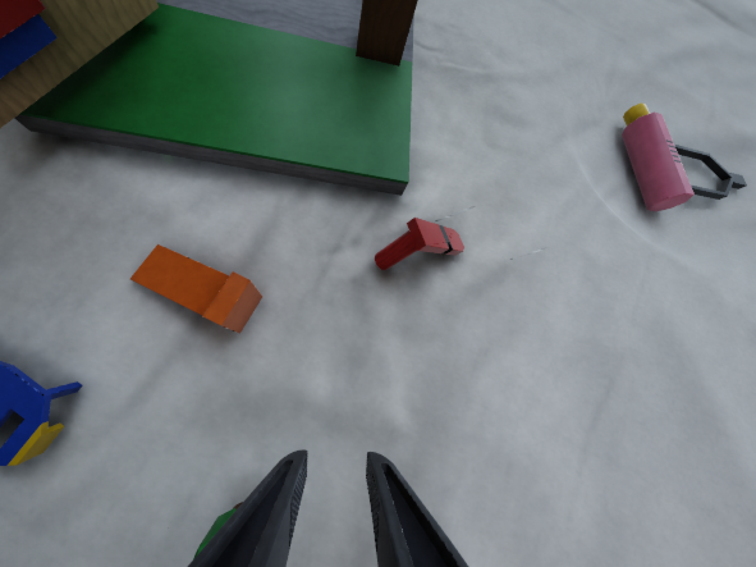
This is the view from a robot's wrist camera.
alignment move for the red bar at (417, 232)?
(A) left: 1.7 inches and up: 3.9 inches
(B) right: 1.7 inches and down: 3.9 inches
(C) right: 1.7 inches and up: 3.9 inches
(D) left: 1.7 inches and down: 3.9 inches
C
how far forward must the claw go to be level with the wedge at (227, 298)
(A) 1.1 inches
(B) 0.7 inches
(C) 1.8 inches
A
Gripper-to-pink cylinder at (651, 163) alignment offset, please.
(A) left: 10.4 inches and down: 7.2 inches
(B) right: 10.4 inches and down: 7.2 inches
(C) right: 10.4 inches and up: 7.2 inches
(D) left: 10.4 inches and up: 7.2 inches
C
does the gripper's pointing line pass within 1 inch of the wedge at (227, 298)
(A) Yes
(B) No
B
